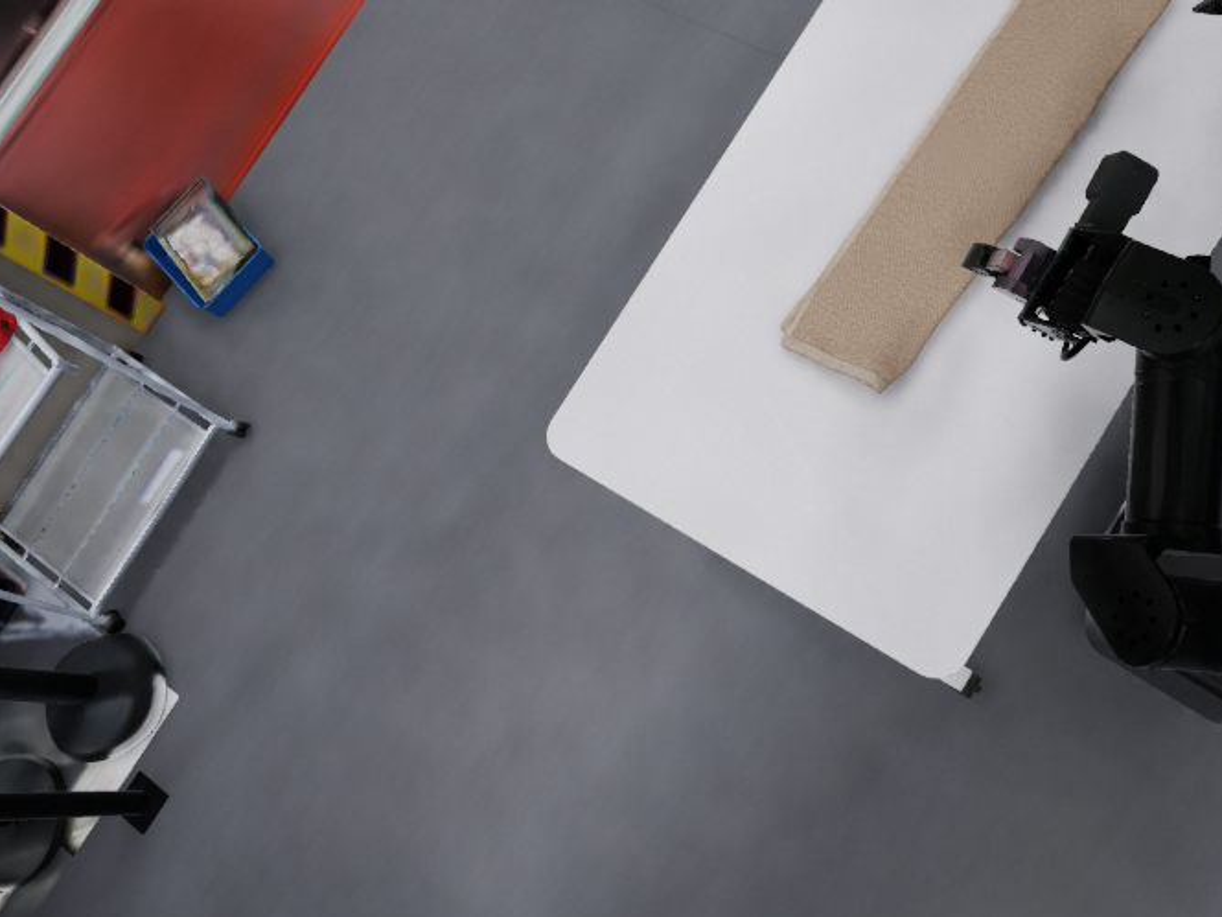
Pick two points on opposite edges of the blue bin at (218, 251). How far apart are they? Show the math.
Real size ≈ 22.7 cm
Opposite edges: (173, 281), (239, 221)
Size in pixels = √((239 − 173)² + (281 − 221)²) = 89 px
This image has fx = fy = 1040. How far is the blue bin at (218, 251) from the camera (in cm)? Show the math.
Distance = focal length × real size ÷ size in pixels = 1040 × 22.7 ÷ 89 = 265.3 cm
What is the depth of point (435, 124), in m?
2.547
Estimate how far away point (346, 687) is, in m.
2.254
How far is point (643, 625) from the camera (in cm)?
212.0
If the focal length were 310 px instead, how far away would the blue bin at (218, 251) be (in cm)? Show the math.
Distance = focal length × real size ÷ size in pixels = 310 × 22.7 ÷ 89 = 79.1 cm
